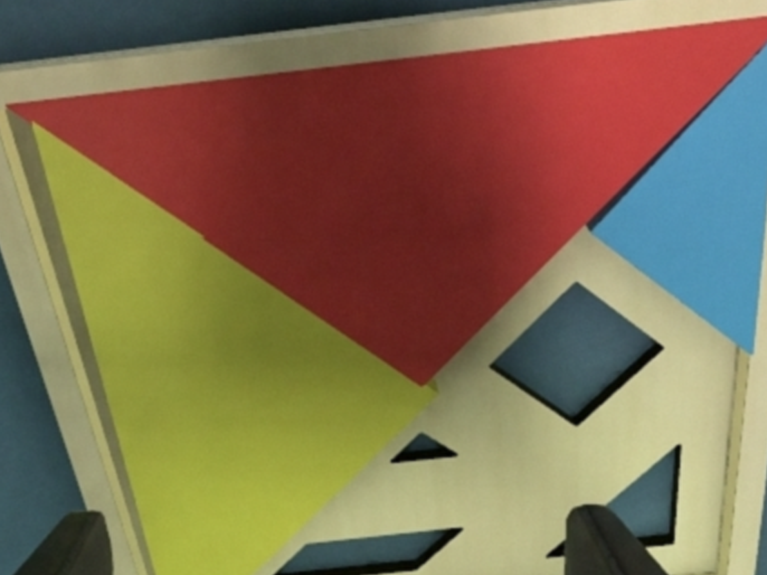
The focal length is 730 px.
1. Do we move right or left to line up with pixel (8, 384)?
left
2. if the hand moves 0.82 inches straight ahead, does it still fall short of pixel (8, 384)
(Y/N)
Y
